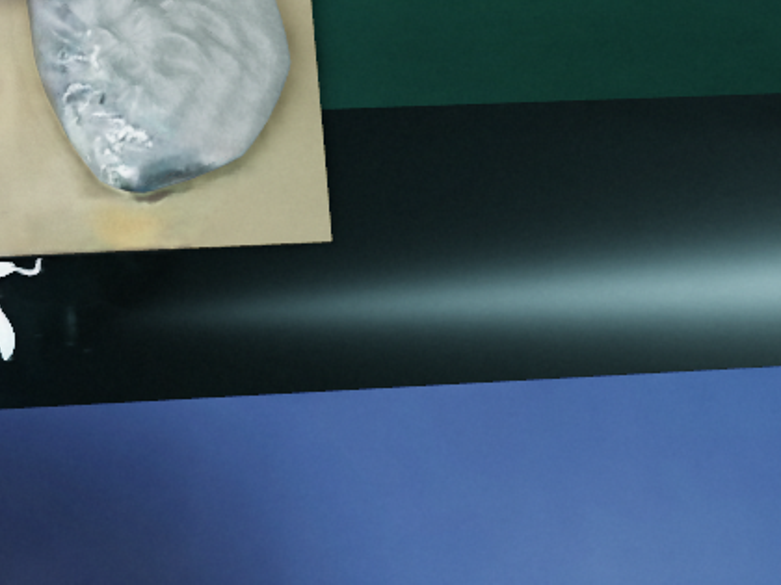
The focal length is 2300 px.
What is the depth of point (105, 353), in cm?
236.1
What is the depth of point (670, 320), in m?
2.460
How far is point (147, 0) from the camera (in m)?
2.439
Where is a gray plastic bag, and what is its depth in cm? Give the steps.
Position in the image: (185, 39)
Edge pixels: (42, 87), (278, 8)
Size in pixels = sqrt((278 - 42)^2 + (87 - 8)^2) = 249 px
Real size: about 26.9 cm
Depth = focal length * real size / size in pixels = 2300 * 26.9 / 249 = 248.5 cm
